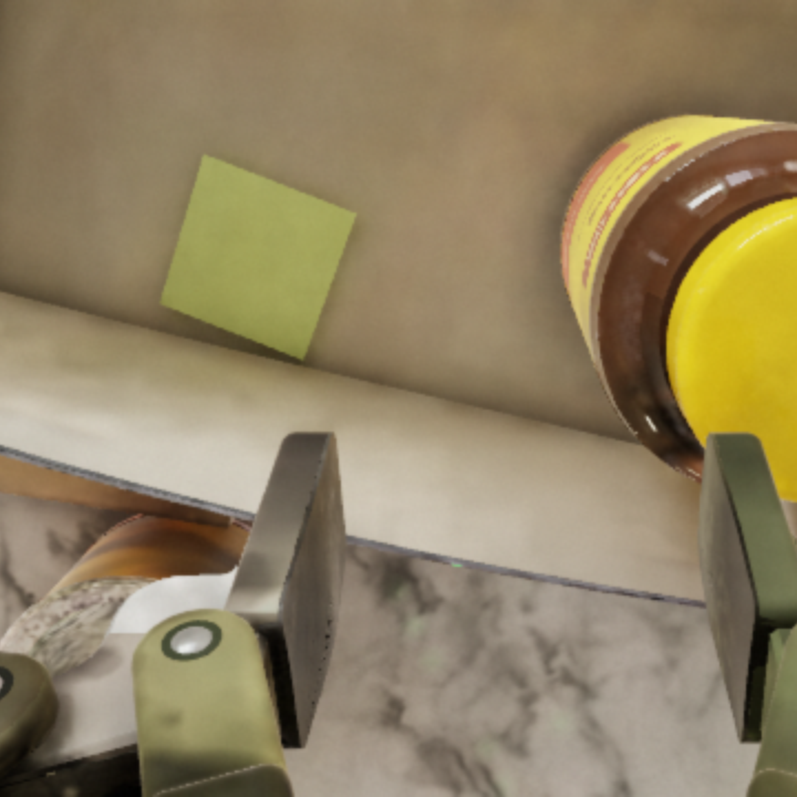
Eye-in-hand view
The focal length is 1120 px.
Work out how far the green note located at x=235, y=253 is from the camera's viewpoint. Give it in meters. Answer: about 0.351 meters
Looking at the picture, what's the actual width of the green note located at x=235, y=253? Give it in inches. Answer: about 1.9 inches
